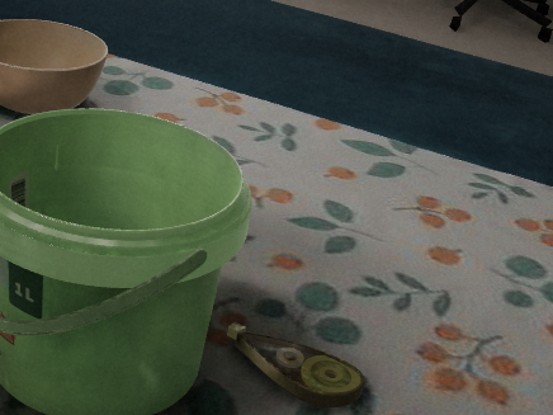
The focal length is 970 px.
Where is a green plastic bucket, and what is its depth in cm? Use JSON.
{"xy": [133, 286], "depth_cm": 44.8}
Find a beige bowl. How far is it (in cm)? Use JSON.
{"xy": [32, 62], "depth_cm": 86.7}
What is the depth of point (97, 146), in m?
0.559
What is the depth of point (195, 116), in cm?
86.5
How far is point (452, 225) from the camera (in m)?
0.757
